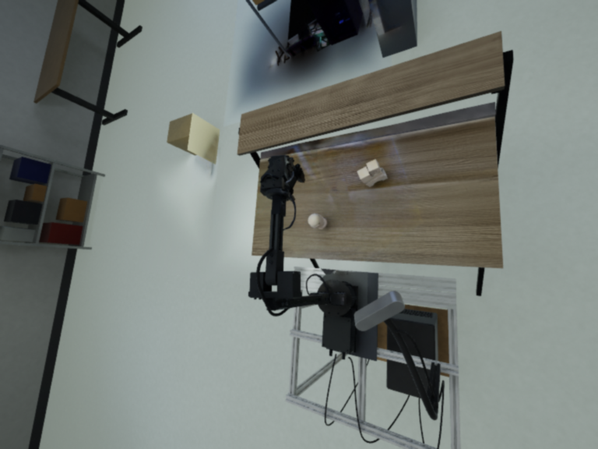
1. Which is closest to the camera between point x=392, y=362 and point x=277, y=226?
point x=277, y=226
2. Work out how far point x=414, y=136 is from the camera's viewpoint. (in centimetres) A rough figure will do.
77
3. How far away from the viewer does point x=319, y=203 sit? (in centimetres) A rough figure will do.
90
